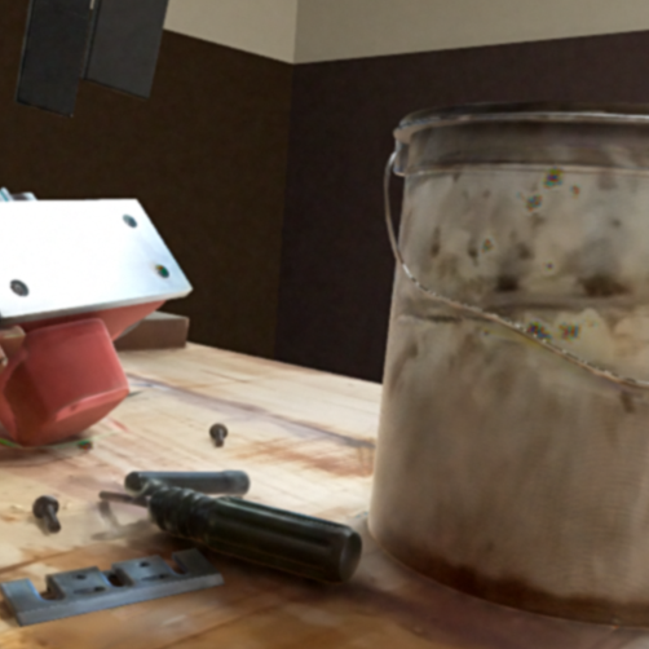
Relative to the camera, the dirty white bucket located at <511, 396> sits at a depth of 350 millimeters.
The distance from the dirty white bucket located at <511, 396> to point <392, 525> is 92 millimeters.
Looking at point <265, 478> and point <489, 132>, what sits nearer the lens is point <489, 132>.
